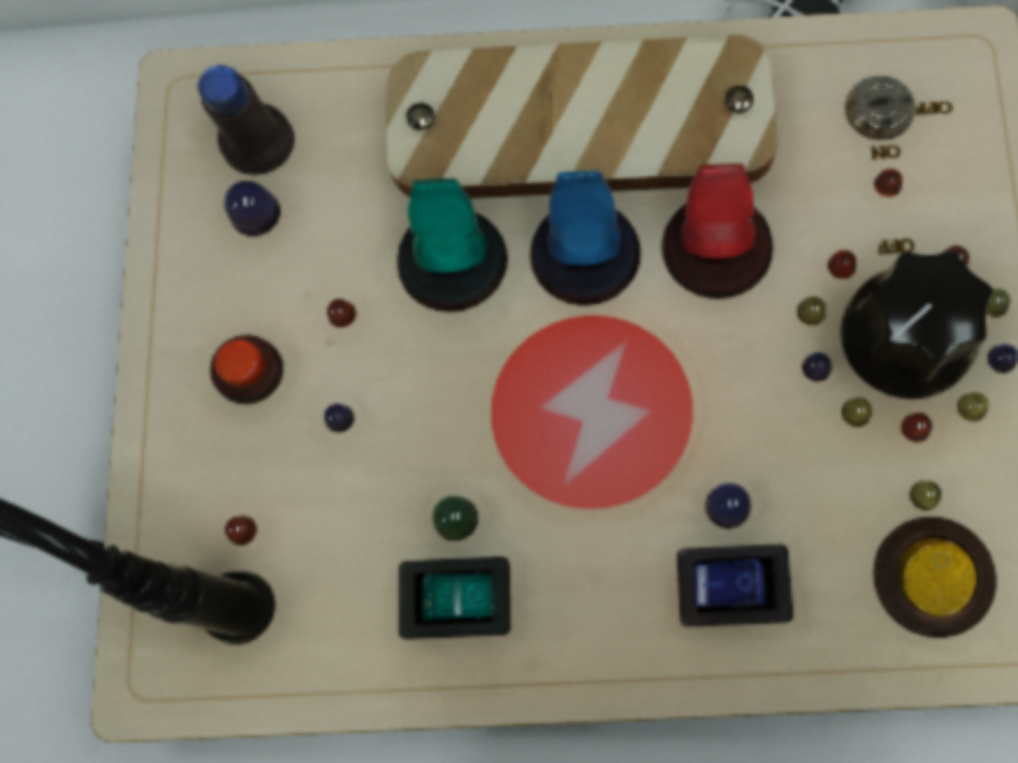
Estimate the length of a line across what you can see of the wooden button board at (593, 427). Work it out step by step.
Physical size ≈ 14.4 cm
Endpoints: (576, 27), (606, 720)
Size in pixels = sqrt((606 - 576)^2 + (720 - 27)^2) = 694 px
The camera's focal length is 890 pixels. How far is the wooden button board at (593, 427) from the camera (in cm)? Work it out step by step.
Distance from the camera = focal length * physical size / size in pixels = 890 * 14.4 / 694 = 18.5 cm
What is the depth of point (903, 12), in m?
0.196
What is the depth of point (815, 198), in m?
0.187
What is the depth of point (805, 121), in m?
0.191
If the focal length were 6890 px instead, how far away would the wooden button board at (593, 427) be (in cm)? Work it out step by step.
Distance from the camera = focal length * physical size / size in pixels = 6890 * 14.4 / 694 = 143.0 cm
